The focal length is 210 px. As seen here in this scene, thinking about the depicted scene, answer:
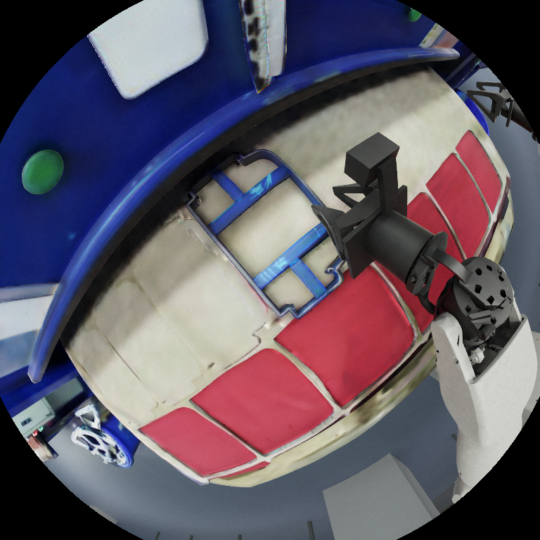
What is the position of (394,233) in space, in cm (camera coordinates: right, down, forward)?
(11.2, -3.3, 15.9)

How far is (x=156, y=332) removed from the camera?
0.298 meters

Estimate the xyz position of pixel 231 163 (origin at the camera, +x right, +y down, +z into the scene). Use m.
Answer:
(-0.060, -0.166, 0.287)

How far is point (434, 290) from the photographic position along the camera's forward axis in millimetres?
315

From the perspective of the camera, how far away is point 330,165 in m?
0.294

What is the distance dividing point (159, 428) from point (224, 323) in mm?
324

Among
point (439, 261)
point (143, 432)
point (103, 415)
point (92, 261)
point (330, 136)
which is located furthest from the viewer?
point (103, 415)

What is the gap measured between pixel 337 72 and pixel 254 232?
265 mm

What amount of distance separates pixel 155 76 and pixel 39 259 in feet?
0.688

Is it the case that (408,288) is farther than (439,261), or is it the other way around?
(408,288)

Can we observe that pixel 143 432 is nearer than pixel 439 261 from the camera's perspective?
No

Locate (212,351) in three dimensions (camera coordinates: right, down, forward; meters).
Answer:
(-0.091, 0.130, 0.301)

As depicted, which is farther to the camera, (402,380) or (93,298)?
(402,380)

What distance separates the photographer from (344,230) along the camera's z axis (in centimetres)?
18.9

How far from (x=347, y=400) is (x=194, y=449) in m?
0.358

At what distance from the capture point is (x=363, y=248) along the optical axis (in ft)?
0.629

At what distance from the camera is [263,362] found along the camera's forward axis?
31.2 cm

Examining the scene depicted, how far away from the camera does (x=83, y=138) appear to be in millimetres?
84

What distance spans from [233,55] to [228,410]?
0.495m

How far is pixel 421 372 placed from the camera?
1.122ft

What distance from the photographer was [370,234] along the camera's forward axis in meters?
0.179

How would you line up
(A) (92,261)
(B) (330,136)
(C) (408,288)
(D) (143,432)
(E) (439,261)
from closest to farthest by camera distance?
(E) (439,261)
(C) (408,288)
(A) (92,261)
(B) (330,136)
(D) (143,432)

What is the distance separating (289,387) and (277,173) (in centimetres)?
34.7
